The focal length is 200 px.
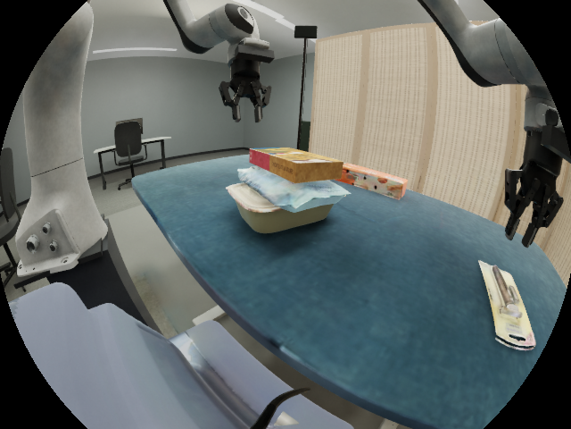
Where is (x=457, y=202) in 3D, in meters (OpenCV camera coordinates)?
(0.904, -0.063, 0.784)

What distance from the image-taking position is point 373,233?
336 mm

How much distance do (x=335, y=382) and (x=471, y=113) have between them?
3.904 ft

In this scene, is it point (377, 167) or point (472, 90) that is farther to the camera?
point (377, 167)

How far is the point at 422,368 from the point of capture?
112 mm

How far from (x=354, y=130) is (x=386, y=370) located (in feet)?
4.707

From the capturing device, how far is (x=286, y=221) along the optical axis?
0.312 m

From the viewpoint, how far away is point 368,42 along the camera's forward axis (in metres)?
0.943

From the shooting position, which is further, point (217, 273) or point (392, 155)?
point (392, 155)

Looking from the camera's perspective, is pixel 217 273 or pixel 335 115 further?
pixel 335 115

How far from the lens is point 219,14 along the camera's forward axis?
273 mm

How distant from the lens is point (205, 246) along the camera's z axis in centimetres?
27.2

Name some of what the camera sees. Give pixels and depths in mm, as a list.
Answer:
- razor (499,279): 180 mm
- flat golden-brown box (299,170): 245 mm
- orange red box (359,177): 585 mm
- black tripod stand (309,34): 988 mm

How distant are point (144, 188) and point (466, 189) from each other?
4.453 ft

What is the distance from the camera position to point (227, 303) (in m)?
0.187

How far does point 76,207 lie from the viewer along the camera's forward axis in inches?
7.34

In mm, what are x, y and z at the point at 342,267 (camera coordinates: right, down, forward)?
(74, 69, 249)

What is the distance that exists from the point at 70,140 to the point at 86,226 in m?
0.137
